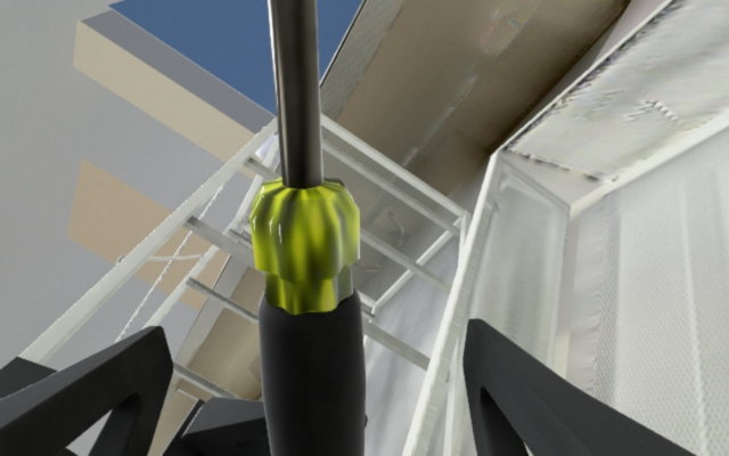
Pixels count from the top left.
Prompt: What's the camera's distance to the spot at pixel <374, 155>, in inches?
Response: 26.1in

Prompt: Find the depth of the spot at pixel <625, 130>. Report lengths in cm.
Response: 37.0cm

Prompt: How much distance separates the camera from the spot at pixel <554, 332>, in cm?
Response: 35.6cm

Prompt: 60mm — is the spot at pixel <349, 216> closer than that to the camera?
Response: no

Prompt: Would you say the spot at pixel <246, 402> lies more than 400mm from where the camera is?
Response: no

